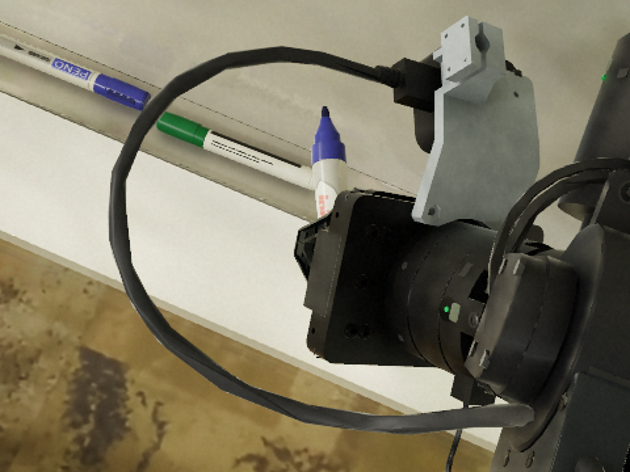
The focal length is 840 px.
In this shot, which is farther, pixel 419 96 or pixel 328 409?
pixel 419 96

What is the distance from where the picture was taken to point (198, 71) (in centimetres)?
27.0

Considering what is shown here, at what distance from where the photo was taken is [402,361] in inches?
13.06

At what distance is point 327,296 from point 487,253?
6.2 centimetres

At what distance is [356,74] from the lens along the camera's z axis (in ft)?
1.035

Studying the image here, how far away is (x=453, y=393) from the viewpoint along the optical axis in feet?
0.976

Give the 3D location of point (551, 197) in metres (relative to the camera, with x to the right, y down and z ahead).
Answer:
(0.068, -0.011, 0.238)

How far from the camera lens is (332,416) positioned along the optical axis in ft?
0.797

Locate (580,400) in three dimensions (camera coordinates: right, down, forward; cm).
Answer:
(5.3, 3.3, 16.5)

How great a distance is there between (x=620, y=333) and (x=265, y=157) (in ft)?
1.615

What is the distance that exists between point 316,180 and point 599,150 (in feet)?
0.579

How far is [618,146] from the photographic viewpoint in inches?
9.86

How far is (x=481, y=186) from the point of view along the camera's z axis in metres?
0.324

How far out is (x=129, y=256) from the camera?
24.5 cm

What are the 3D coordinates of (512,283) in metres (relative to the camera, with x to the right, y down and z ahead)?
(0.045, 0.011, 0.190)

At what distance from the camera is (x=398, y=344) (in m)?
0.329

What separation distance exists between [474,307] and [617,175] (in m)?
0.072

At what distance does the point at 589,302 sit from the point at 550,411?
0.024m

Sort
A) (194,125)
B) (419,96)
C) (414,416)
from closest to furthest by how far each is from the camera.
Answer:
(414,416), (419,96), (194,125)

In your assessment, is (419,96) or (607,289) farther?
(419,96)

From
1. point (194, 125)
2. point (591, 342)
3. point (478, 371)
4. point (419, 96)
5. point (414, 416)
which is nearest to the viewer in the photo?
point (591, 342)

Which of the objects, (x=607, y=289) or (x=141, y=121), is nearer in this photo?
(x=607, y=289)

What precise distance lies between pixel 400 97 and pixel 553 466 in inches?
7.48
